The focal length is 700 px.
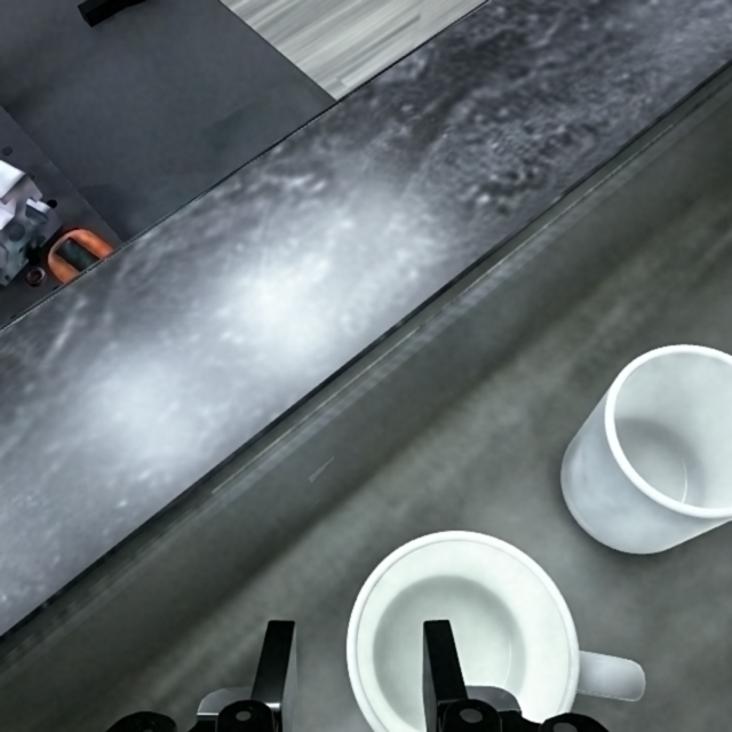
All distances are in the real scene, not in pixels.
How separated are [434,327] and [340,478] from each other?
0.086m

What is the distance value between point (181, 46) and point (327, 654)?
0.373 meters

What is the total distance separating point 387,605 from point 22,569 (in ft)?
0.535

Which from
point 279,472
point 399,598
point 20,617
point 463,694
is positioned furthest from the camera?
point 399,598

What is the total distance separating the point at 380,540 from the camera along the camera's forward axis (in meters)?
0.336

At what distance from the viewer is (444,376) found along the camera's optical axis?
0.950 feet

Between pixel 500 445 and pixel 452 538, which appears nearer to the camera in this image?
pixel 452 538

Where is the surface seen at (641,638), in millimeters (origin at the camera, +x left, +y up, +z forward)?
(-124, -123, 317)

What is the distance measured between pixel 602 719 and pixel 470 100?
10.38 inches

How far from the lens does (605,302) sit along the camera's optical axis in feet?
1.216

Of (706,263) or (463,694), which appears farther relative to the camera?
(706,263)

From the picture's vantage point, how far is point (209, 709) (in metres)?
0.154

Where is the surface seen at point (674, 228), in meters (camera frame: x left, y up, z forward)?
(-0.166, 0.074, 0.377)

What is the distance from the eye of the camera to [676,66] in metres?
0.261

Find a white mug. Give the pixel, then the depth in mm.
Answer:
[657, 428], 343 mm

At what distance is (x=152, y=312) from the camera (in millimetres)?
229

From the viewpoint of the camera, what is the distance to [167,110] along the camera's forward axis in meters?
0.427

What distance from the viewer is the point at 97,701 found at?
0.927 feet
